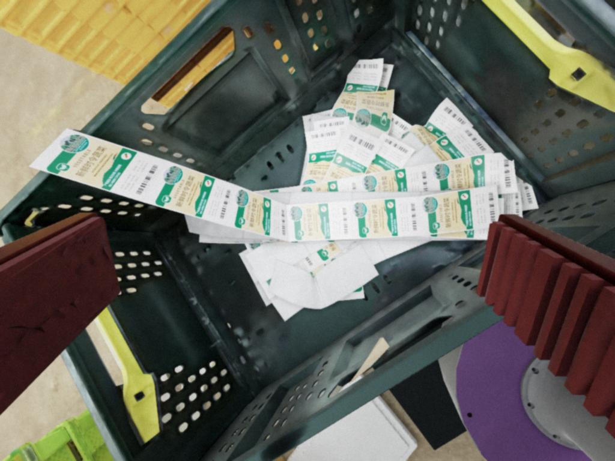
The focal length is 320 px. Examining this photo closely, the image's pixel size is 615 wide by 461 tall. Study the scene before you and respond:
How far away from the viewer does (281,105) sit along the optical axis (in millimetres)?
522

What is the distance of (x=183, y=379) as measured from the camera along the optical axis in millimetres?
466

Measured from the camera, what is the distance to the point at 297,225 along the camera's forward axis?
0.55m

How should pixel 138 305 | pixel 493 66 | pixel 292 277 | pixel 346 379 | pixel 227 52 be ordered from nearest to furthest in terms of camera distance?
pixel 346 379 → pixel 493 66 → pixel 138 305 → pixel 292 277 → pixel 227 52

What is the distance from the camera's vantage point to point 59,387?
4.866ft

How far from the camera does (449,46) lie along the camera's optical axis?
1.459 feet

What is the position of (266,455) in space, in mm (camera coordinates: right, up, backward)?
(-36, -203, -285)

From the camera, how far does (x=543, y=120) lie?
1.241ft

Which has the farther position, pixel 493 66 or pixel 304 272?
pixel 304 272

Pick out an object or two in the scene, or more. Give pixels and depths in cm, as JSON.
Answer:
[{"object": "yellow crate", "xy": [103, 18], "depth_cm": 77.4}, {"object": "beige strip", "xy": [375, 353], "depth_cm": 31.3}, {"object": "long label strip", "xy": [317, 216], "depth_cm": 53.9}]

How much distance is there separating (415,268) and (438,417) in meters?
0.87

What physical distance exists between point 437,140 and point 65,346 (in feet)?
1.80

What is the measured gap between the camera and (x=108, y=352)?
142.8cm

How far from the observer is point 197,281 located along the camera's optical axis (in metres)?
0.63

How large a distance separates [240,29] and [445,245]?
16.77 inches

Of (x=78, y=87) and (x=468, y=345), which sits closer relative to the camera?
(x=468, y=345)

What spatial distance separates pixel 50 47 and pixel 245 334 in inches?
32.17

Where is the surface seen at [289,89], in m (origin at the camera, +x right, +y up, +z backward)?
(-0.028, 0.222, -0.496)
